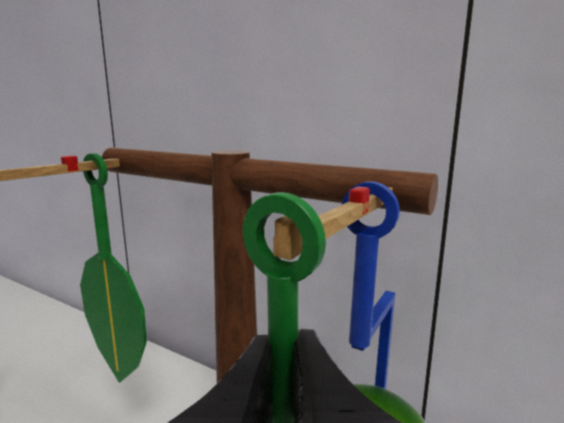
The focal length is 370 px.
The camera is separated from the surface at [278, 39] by 334 mm.
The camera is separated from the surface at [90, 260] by 303 mm.
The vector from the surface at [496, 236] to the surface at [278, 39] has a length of 245 mm.
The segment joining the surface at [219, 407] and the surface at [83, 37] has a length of 521 mm.
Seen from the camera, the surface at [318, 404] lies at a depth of 73 mm.
